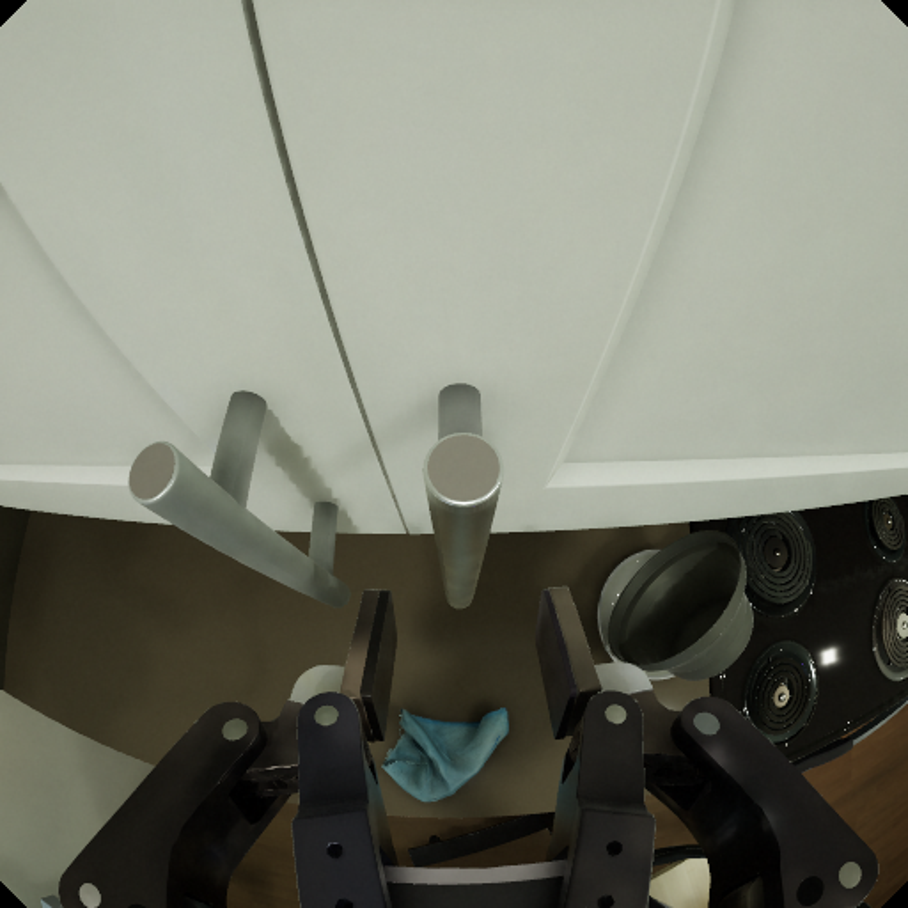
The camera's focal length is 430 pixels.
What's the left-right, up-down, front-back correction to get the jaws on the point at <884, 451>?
right 0.224 m, up 0.030 m, forward 0.045 m
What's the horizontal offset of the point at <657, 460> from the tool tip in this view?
right 0.072 m
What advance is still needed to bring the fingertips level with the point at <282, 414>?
0.010 m
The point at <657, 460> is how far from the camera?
0.148 m
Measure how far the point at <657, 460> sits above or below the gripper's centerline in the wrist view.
up 0.026 m
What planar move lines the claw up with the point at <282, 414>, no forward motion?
left 0.048 m, up 0.055 m
